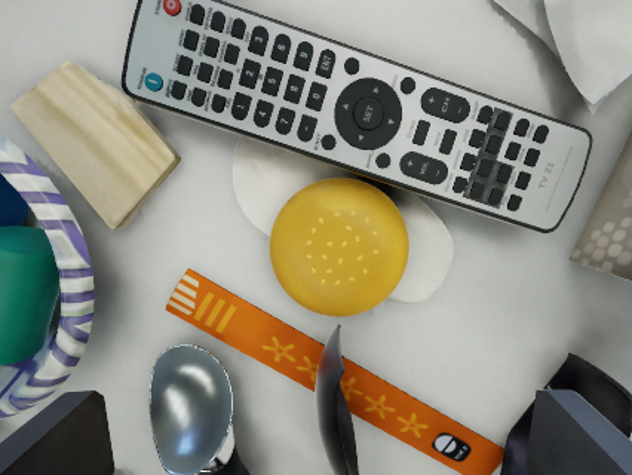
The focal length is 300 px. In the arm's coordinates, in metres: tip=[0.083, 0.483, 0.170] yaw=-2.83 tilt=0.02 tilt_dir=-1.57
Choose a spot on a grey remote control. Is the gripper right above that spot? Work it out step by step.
Grey remote control: pixel (521, 158)
Where the gripper would land: (328, 288)
Gap right in the image ≈ 0.086 m
Gap up in the image ≈ 0.062 m
Image right, in the arm's axes = (cos(yaw), sin(yaw)) = (cos(-2.83), sin(-2.83)) = (-0.952, -0.307)
Image up, in the arm's axes = (-sin(yaw), cos(yaw)) = (0.307, -0.952)
Move = gap right · image right + gap up · image up = 0.086 · (-0.952, -0.307) + 0.062 · (0.307, -0.952) = (-0.063, -0.085) m
Target = tip + move = (0.083, 0.483) + (-0.063, -0.085) = (0.020, 0.398) m
Distance to move = √((-0.063)² + (-0.085)²) = 0.106 m
Lined up (within 0.02 m)? 0.106 ≥ 0.02, so no
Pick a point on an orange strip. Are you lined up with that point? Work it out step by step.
Orange strip: pixel (266, 340)
Where the gripper would land: (328, 288)
Gap right in the image ≈ -0.036 m
Gap up in the image ≈ -0.036 m
Image right, in the arm's axes = (cos(yaw), sin(yaw)) = (cos(-2.83), sin(-2.83)) = (-0.952, -0.307)
Image up, in the arm's axes = (-sin(yaw), cos(yaw)) = (0.307, -0.952)
Move = gap right · image right + gap up · image up = -0.036 · (-0.952, -0.307) + (-0.036) · (0.307, -0.952) = (0.023, 0.045) m
Target = tip + move = (0.083, 0.483) + (0.023, 0.045) = (0.106, 0.528) m
Distance to move = √(0.023² + 0.045²) = 0.051 m
Lined up (within 0.02 m)? 0.051 ≥ 0.02, so no
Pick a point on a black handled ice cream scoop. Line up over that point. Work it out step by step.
Black handled ice cream scoop: pixel (209, 444)
Where the gripper would land: (328, 288)
Gap right in the image ≈ -0.063 m
Gap up in the image ≈ -0.084 m
Image right, in the arm's axes = (cos(yaw), sin(yaw)) = (cos(-2.83), sin(-2.83)) = (-0.952, -0.307)
Image up, in the arm's axes = (-sin(yaw), cos(yaw)) = (0.307, -0.952)
Move = gap right · image right + gap up · image up = -0.063 · (-0.952, -0.307) + (-0.084) · (0.307, -0.952) = (0.034, 0.099) m
Target = tip + move = (0.083, 0.483) + (0.034, 0.099) = (0.117, 0.582) m
Distance to move = √(0.034² + 0.099²) = 0.105 m
Lined up before moving (within 0.02 m)? 0.105 ≥ 0.02, so no
